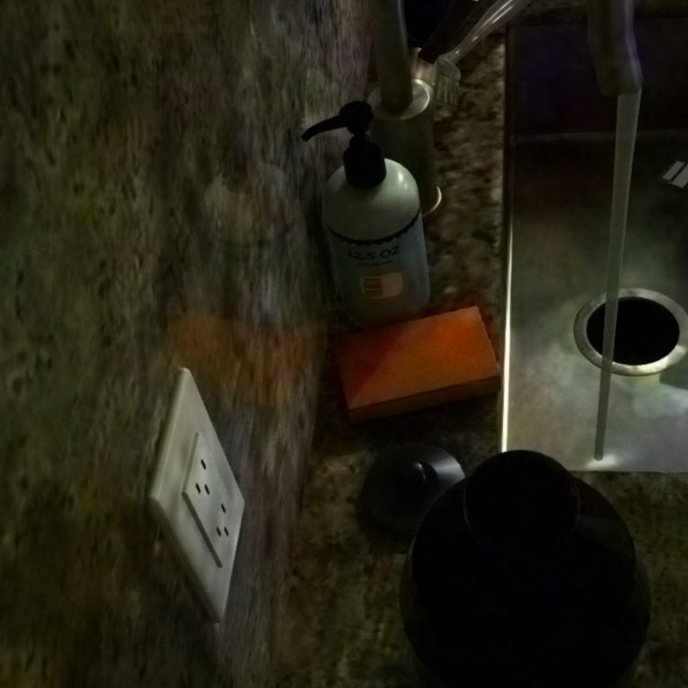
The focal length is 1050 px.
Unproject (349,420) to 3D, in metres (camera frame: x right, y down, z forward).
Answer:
(0.004, 0.054, 0.740)

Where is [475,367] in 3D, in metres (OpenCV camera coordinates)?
(0.091, 0.017, 0.730)

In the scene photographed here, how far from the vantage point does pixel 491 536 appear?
35.7cm

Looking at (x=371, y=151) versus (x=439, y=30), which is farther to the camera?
(x=439, y=30)

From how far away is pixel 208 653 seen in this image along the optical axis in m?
0.493

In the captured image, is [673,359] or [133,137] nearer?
[133,137]

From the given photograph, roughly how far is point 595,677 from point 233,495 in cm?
20.3

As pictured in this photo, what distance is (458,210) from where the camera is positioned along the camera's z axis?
0.858 metres

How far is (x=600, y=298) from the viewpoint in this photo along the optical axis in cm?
98.6

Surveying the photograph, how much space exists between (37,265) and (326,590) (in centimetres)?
38.7

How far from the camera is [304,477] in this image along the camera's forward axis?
2.310 ft

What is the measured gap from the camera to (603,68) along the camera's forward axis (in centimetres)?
57.9

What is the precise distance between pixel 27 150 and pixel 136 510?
0.492ft

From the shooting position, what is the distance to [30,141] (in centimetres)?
32.3

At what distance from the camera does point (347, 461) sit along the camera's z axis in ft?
2.356

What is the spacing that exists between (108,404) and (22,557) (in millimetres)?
79

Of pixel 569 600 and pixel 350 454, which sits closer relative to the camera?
pixel 569 600
